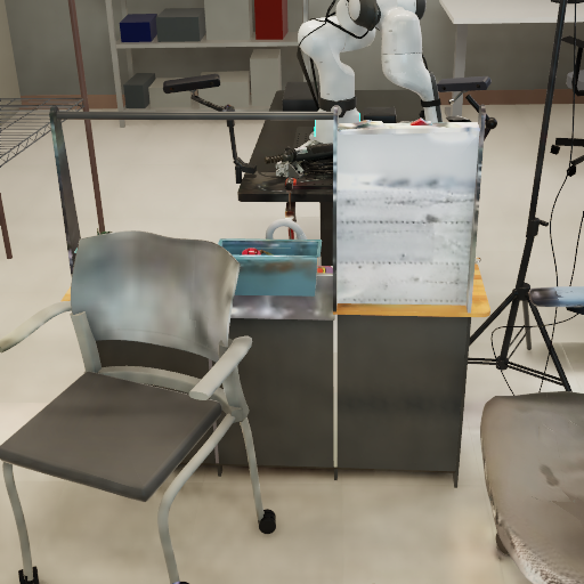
* **the light stand located at (530, 232) depth:** 2.60 m
* **point (293, 105) depth estimate:** 3.37 m
* **line length the gray faucet spout located at (269, 232) to the chair located at (116, 293):** 0.41 m
